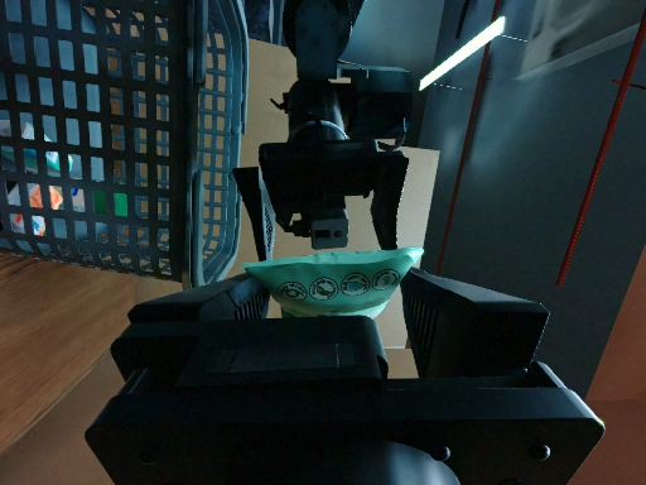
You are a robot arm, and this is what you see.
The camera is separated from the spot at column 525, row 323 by 3 inches.
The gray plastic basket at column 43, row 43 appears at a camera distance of 14 inches.
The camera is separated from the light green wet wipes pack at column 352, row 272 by 5 inches.
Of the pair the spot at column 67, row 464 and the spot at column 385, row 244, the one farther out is the spot at column 67, row 464.
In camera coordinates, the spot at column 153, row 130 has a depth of 11 inches.
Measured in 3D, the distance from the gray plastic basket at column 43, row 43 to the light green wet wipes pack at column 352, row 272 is 22 inches.
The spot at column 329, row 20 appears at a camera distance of 8 inches.
